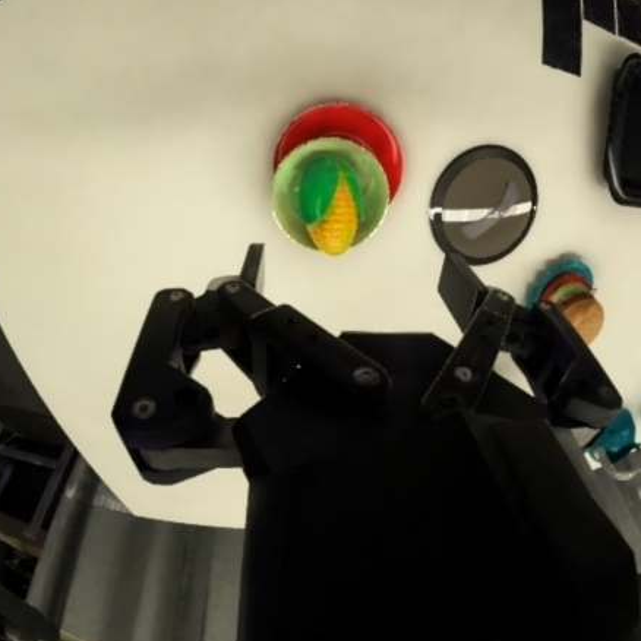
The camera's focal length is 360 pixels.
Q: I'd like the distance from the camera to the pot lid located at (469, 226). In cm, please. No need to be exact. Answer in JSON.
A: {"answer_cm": 28}
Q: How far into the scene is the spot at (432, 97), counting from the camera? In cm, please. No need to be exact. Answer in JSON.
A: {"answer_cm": 23}
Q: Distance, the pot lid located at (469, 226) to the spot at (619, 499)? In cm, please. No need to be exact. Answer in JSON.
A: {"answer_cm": 119}
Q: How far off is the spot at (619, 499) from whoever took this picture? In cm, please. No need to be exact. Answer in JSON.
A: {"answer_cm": 77}
